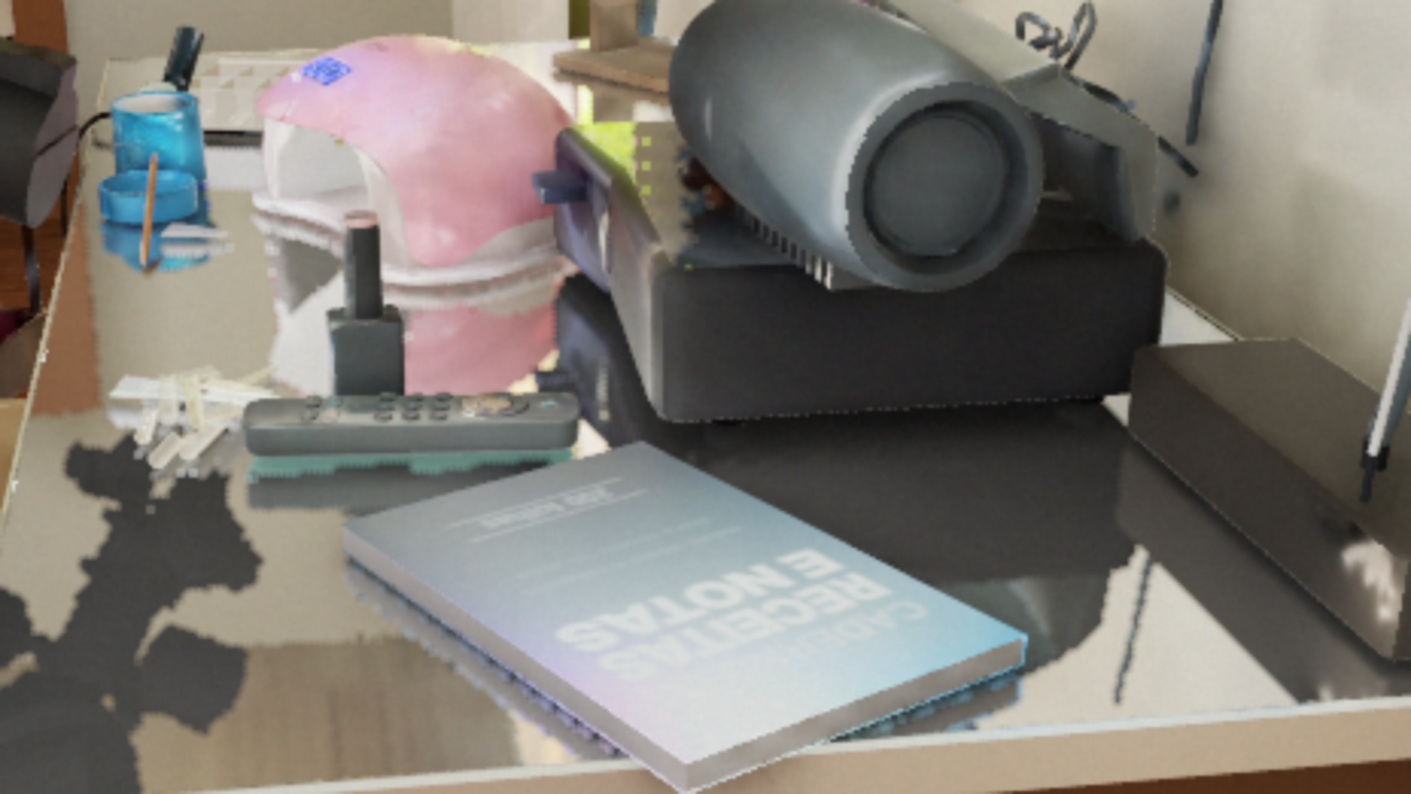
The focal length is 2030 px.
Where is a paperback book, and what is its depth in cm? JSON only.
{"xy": [722, 582], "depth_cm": 72.2}
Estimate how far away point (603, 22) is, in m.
1.605
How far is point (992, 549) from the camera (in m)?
0.776
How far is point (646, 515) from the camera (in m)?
0.777
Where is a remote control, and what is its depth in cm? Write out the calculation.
Location: (439, 433)
Edges: (240, 424), (580, 424)
Span in the image = 580 - 240 = 340 px
Actual span ≈ 14.3 cm
Depth = focal length · actual span / span in the image = 2030 · 14.3 / 340 = 85.4 cm
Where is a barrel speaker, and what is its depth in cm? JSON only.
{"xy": [859, 190], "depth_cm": 75.3}
